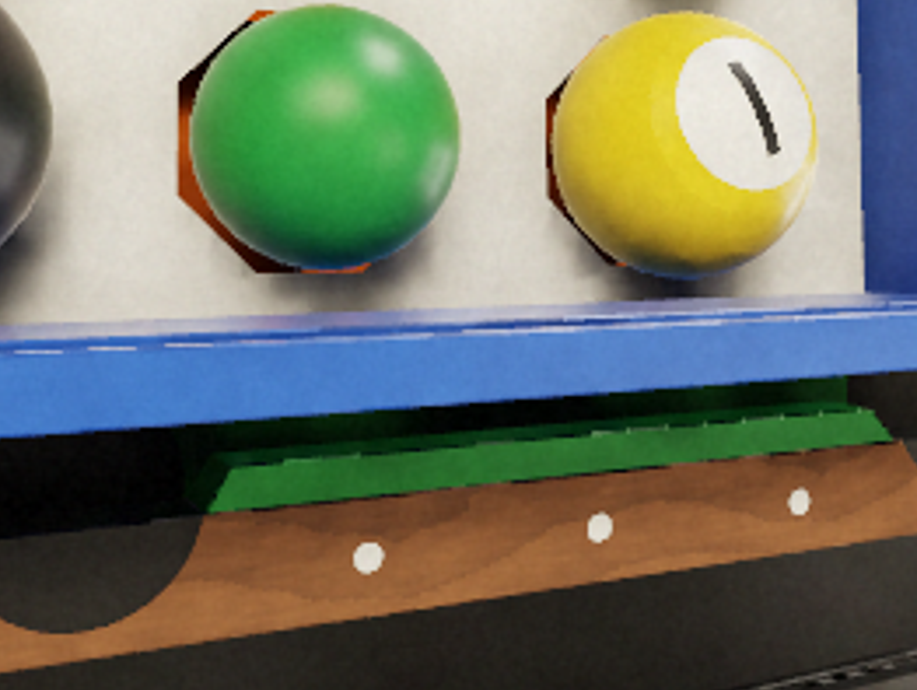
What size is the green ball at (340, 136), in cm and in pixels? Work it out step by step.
True size ≈ 2.9 cm
Edge pixels: (189, 136), (461, 136)
Size in the image = 461 − 189 = 272 px
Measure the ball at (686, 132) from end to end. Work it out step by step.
True size ≈ 3.3 cm
Edge pixels: (686, 10), (686, 280)
Size in the image = 280 − 10 = 270 px
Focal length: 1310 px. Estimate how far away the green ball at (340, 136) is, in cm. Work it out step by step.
Depth = focal length × true size ÷ size in the image = 1310 × 2.9 ÷ 272 = 14.0 cm
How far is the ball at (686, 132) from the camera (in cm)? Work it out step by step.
Depth = focal length × true size ÷ size in the image = 1310 × 3.3 ÷ 270 = 16.0 cm
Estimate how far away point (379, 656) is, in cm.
29.0
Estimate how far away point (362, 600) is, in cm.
15.5
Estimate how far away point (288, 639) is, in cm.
28.1
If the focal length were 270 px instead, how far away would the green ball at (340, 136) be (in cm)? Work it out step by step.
Depth = focal length × true size ÷ size in the image = 270 × 2.9 ÷ 272 = 2.9 cm
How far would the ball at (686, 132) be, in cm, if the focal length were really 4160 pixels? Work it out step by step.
Depth = focal length × true size ÷ size in the image = 4160 × 3.3 ÷ 270 = 50.8 cm
